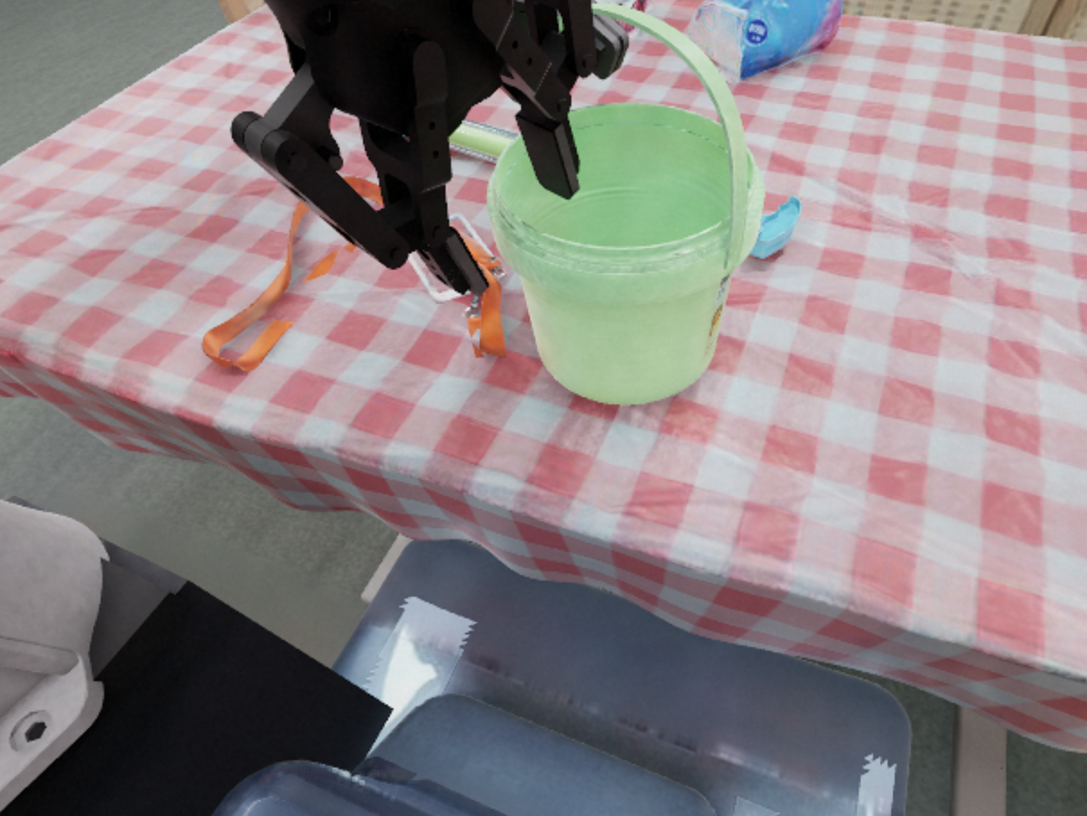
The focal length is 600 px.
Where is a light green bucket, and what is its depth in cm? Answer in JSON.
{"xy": [645, 227], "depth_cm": 41.0}
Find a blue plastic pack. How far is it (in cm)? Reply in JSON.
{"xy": [755, 29], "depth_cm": 57.9}
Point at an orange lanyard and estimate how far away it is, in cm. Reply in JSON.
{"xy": [214, 340], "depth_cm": 41.2}
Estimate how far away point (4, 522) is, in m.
0.271
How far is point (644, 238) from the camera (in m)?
0.417
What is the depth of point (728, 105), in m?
0.250
